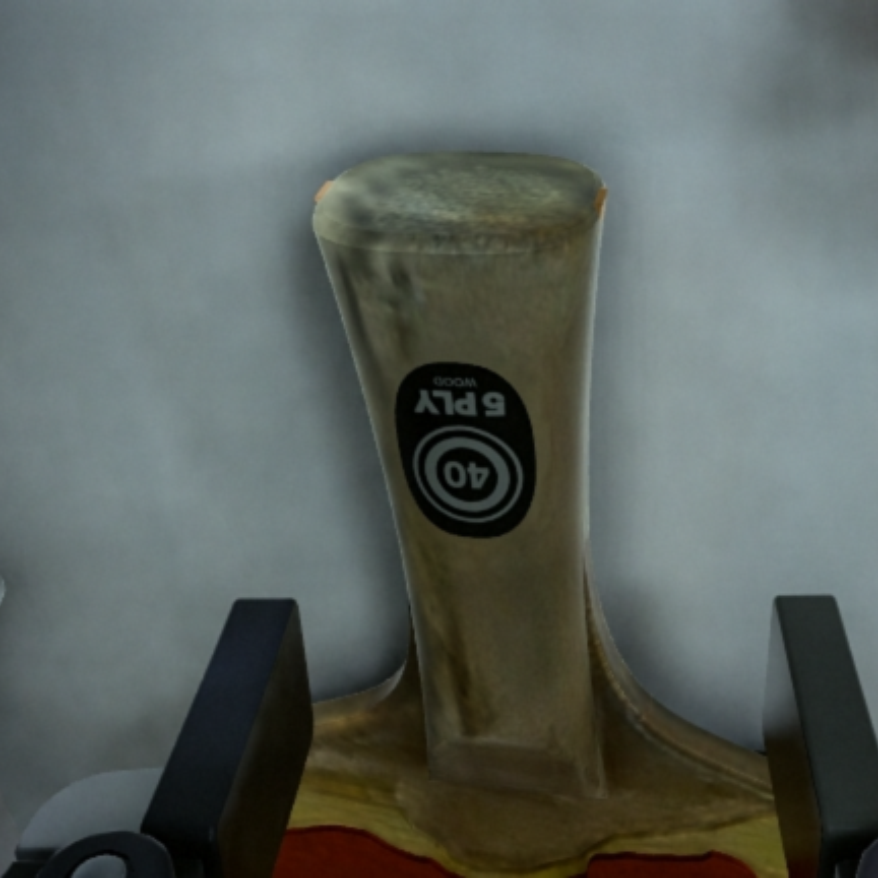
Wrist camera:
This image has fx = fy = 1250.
Operator: Work out how the tool tip must move in its own frame to touch the surface at column 57, row 224. I need it in m.
Robot: 0.065 metres to the left, then 0.041 metres up, then 0.039 metres forward
Operator: The surface at column 255, row 511 - right of the hand or not?
Robot: no
Operator: Is the surface at column 255, row 511 beyond where the jaws end up after a 0.063 metres advance along their pointing direction?
Robot: no
Operator: Measure the gap from the fingertips to the surface at column 470, row 362. I need it in m.
Robot: 0.037 metres
